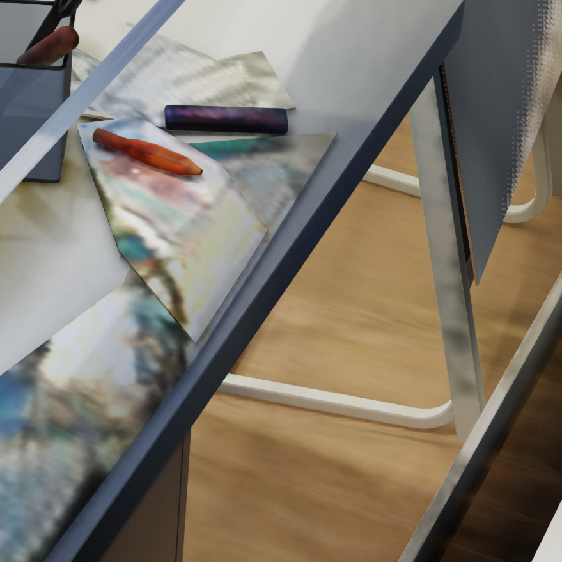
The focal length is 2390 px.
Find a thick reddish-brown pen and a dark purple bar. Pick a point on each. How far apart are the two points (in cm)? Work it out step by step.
Thick reddish-brown pen: at (55, 47), depth ≈ 148.6 cm
Dark purple bar: at (230, 121), depth ≈ 159.2 cm
Difference across the image ≈ 12.0 cm
Depth difference = 159.2 - 148.6 = 10.6 cm
Straight-line distance = sqrt(difference across the image^2 + depth difference^2) = sqrt(12.0^2 + 10.6^2) = 16.0 cm
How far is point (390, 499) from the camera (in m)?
2.382
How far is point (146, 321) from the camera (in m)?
1.436
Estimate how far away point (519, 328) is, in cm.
260.4
